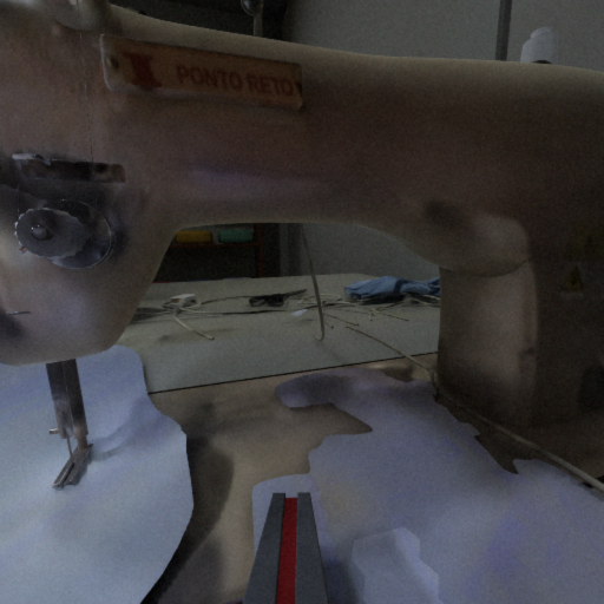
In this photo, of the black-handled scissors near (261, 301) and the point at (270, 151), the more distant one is the black-handled scissors near (261, 301).
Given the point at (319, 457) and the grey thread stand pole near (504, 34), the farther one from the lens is the grey thread stand pole near (504, 34).
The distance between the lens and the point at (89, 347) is 0.148 m.
